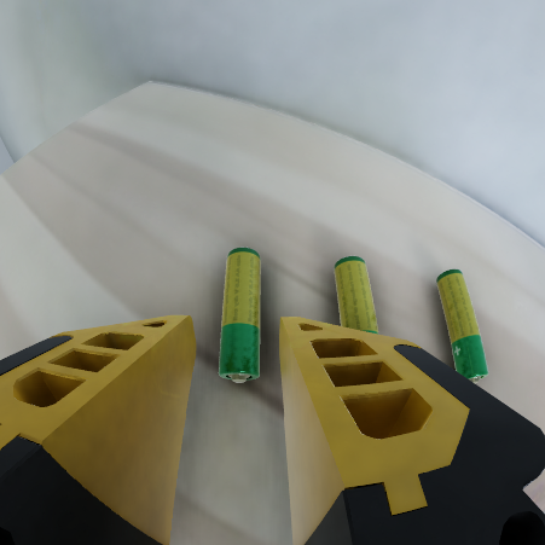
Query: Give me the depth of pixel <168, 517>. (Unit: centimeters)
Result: It's about 5 centimeters away.
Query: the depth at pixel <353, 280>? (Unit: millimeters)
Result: I'd estimate 107 millimeters.
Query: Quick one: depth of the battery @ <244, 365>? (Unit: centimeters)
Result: Its depth is about 9 centimeters.
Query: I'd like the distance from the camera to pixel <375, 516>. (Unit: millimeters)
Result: About 17 millimeters.
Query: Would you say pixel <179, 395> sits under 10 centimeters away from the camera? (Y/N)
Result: Y
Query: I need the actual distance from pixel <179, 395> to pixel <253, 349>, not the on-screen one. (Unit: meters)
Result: I'd say 0.03 meters.
